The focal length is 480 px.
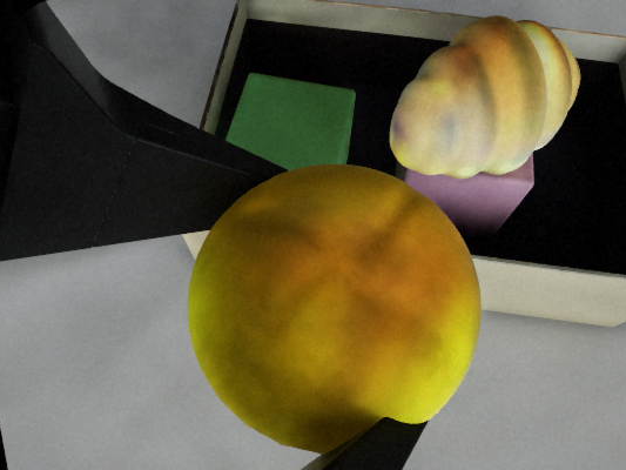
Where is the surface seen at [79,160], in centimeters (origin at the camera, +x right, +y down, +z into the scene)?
(-4.5, -1.4, 9.4)

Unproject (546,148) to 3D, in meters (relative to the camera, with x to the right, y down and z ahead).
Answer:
(0.156, -0.058, 0.314)

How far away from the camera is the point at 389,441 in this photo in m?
0.09

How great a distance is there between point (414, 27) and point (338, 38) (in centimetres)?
4.8

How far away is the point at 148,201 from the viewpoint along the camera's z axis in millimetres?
110

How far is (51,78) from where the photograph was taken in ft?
0.26

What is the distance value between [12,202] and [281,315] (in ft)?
0.19

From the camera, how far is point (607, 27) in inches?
14.56

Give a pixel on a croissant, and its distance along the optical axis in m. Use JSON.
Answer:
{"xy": [445, 123], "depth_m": 0.204}

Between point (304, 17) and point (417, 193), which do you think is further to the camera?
point (304, 17)

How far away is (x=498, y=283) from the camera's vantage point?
0.23 meters

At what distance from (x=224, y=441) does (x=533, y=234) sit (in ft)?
0.69

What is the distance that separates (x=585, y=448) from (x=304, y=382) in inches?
8.53

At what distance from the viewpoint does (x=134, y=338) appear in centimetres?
25.9

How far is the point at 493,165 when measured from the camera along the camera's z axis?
0.22 m

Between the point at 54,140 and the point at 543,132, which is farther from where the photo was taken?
the point at 543,132

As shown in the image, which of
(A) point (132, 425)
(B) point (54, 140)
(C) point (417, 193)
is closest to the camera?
(B) point (54, 140)

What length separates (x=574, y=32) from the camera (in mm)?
274
